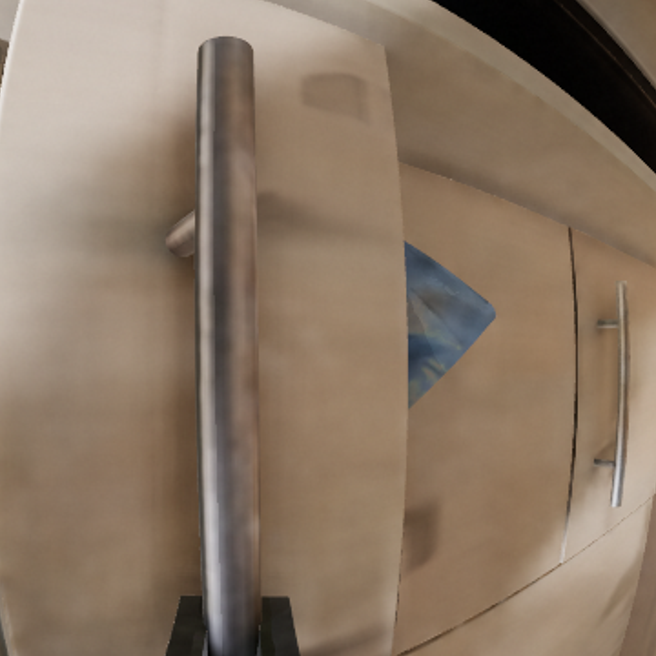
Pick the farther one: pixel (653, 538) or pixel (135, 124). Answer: pixel (653, 538)
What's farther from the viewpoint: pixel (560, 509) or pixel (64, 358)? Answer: pixel (560, 509)
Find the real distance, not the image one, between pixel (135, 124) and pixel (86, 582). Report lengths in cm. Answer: 10.9
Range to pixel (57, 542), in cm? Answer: 9.0
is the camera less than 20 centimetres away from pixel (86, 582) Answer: yes
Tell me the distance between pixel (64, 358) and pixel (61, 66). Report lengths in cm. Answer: 7.1
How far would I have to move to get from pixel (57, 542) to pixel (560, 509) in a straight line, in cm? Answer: 40.3
